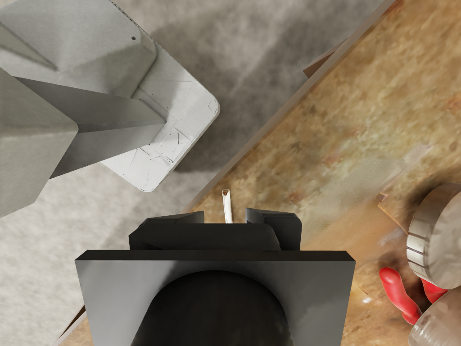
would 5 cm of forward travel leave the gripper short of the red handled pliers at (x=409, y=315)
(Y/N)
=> N
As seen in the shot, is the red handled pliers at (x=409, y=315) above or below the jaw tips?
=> below
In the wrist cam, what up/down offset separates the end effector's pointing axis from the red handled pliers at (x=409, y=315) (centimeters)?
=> 15.0 cm down
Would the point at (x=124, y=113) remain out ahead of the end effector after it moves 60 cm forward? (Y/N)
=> N
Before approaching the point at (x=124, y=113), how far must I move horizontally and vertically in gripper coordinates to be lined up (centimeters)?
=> 26.3 cm left and 13.0 cm up
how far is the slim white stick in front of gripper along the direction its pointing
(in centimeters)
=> 1.5 cm
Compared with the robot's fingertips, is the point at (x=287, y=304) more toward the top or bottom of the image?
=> bottom
